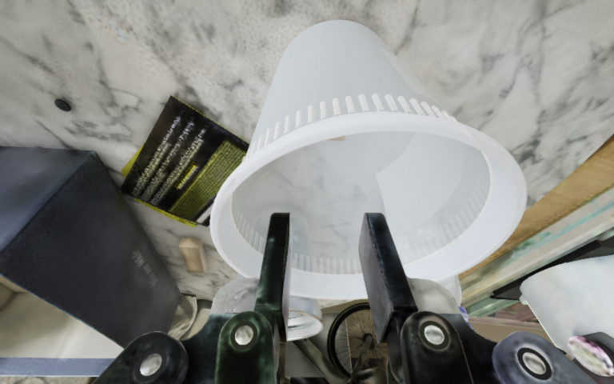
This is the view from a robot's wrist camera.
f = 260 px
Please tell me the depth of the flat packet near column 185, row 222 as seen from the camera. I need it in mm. 324
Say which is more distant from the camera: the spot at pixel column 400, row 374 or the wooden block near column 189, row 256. wooden block near column 189, row 256
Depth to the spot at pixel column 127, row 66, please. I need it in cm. 18.7
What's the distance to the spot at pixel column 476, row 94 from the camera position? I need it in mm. 204
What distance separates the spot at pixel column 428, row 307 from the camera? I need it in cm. 6.9
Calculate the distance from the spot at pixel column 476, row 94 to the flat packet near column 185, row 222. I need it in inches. 12.8
